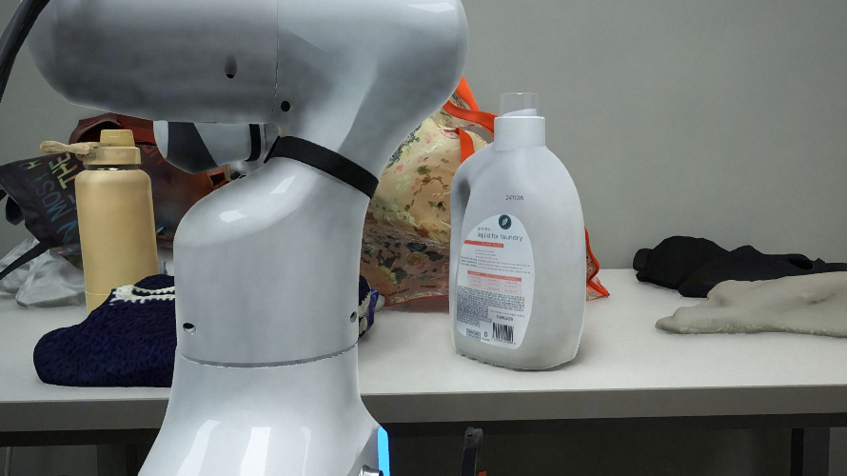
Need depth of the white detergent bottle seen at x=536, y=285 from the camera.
82.0 centimeters
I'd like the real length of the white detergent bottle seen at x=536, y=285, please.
27.4 centimeters
